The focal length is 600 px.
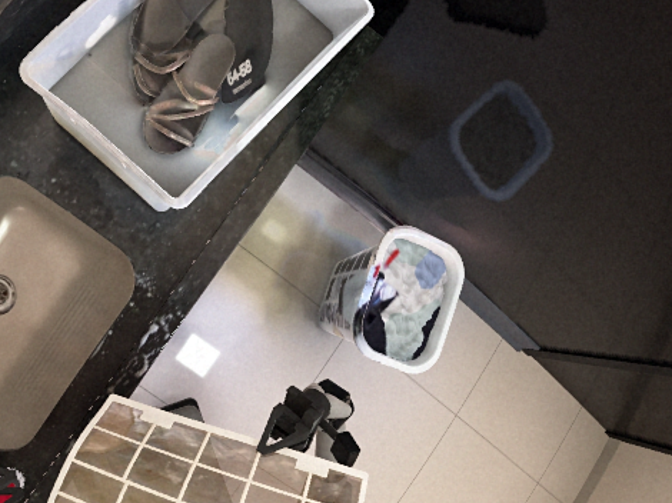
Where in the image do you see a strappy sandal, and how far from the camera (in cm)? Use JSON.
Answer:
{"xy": [200, 70], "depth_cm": 102.3}

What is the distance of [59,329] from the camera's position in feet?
3.915

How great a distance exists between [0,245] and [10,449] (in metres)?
0.471

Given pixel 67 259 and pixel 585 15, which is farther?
pixel 67 259

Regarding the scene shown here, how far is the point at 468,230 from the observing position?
194.2 centimetres

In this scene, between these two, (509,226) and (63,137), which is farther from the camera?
(509,226)

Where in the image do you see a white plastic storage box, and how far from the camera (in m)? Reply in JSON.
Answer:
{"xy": [100, 47], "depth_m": 0.982}

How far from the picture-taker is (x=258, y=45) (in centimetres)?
107.9

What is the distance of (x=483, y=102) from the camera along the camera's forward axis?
4.356ft

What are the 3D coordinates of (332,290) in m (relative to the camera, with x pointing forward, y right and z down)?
(2.141, -0.013, 0.139)

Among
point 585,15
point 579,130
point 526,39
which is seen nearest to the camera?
point 585,15

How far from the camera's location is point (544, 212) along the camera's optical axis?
1.565 metres

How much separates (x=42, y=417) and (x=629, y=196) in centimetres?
136.8

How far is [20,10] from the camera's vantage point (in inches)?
37.13

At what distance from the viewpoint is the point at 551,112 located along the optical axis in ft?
3.984

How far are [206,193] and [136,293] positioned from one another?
24.3cm

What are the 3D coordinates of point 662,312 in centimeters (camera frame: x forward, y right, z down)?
(156.2, 94.8, 14.6)

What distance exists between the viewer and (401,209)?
2117 mm

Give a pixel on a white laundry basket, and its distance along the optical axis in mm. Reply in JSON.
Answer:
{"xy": [401, 325], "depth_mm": 1797}

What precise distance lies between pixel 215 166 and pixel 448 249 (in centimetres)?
107.5
